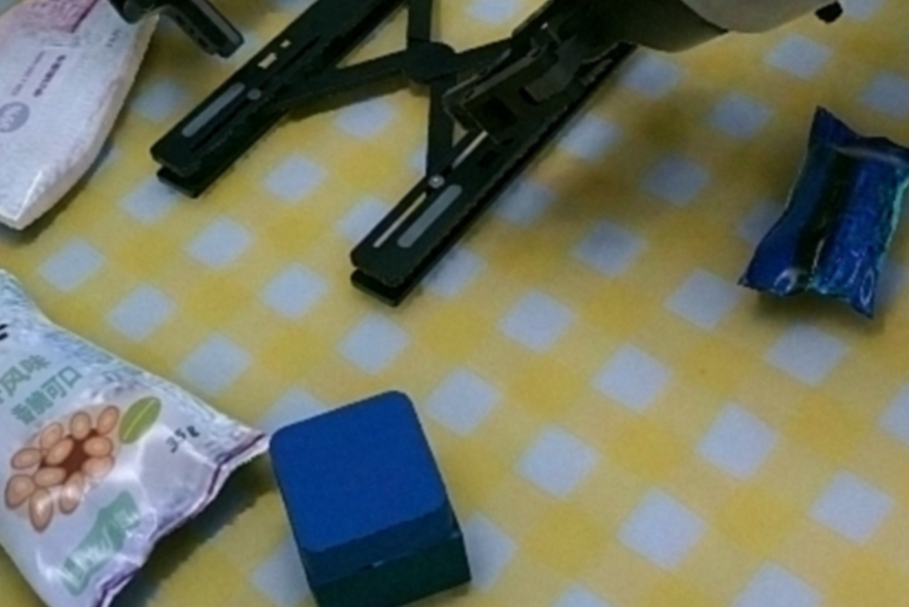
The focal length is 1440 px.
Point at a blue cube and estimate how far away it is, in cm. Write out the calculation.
Pixel: (393, 530)
Edge pixels: (332, 410), (401, 604)
Size in the image = √((401 - 332)² + (604 - 410)²) = 206 px
Physical size ≈ 8.2 cm
Depth = focal length × physical size / size in the image = 1440 × 8.2 / 206 = 57.3 cm
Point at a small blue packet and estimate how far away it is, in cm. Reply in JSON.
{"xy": [846, 243], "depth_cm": 63.1}
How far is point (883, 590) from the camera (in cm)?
55.8
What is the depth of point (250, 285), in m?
0.71
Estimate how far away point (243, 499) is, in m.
0.63
